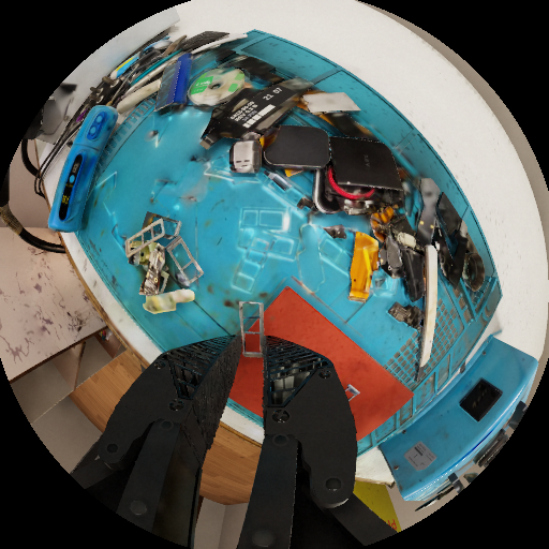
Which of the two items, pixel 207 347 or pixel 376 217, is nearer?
pixel 207 347

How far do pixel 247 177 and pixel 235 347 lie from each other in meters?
0.11

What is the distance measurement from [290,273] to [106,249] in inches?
6.29

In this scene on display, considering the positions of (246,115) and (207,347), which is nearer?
(207,347)

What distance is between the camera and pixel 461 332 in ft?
0.45

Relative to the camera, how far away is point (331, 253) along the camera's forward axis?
0.421ft

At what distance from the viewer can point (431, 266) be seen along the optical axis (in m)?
0.12

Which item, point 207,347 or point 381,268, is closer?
point 207,347

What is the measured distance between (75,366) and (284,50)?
1.00m

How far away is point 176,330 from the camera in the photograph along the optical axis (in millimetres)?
137

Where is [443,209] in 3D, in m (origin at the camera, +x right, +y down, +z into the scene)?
(0.142, -0.055, 0.117)

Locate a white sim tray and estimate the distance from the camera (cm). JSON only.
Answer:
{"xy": [261, 315], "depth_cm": 11.2}

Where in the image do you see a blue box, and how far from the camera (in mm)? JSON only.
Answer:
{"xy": [414, 446], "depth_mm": 120}

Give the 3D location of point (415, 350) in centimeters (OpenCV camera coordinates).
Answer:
(12.9, 6.9, 13.9)

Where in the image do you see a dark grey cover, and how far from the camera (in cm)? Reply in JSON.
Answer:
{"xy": [295, 149], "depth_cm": 11.2}

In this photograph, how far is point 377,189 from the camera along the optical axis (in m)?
0.11

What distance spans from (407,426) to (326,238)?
24.4 cm

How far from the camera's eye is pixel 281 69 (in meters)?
0.11

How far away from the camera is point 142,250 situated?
0.406 feet

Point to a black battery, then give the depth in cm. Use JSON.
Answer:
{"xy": [364, 163], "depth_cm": 11.0}

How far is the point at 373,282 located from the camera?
0.13 m
